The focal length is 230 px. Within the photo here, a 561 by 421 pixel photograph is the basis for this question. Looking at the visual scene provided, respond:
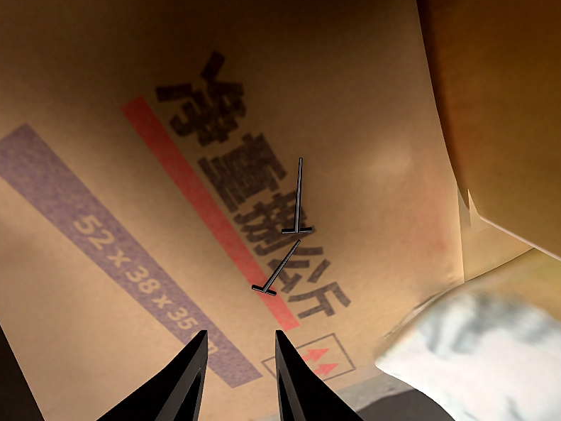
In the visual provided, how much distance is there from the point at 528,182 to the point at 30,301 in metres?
0.423

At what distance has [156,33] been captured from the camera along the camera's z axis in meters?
0.128

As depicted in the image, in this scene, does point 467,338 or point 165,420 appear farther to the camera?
point 467,338

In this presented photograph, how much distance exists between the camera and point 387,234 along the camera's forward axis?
24.4cm

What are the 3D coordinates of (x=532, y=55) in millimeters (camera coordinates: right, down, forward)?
(112, -72, 112)

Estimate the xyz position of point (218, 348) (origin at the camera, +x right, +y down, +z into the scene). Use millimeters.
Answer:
(-82, 164, 288)

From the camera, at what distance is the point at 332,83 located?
0.541 feet

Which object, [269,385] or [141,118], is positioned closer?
[141,118]

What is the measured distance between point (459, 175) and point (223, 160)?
20.4 cm

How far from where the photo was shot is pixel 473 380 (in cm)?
25.7

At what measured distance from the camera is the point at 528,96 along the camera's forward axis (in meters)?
0.125

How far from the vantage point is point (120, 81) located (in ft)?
0.448

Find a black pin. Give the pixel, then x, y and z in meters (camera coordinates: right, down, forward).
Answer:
(287, 231), at (0.003, 0.017, 0.216)

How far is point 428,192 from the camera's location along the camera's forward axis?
22.7cm

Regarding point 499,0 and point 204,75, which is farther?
point 204,75

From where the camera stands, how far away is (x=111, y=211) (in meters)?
0.180

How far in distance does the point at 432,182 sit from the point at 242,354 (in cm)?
28.7

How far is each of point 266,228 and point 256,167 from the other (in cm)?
6.2
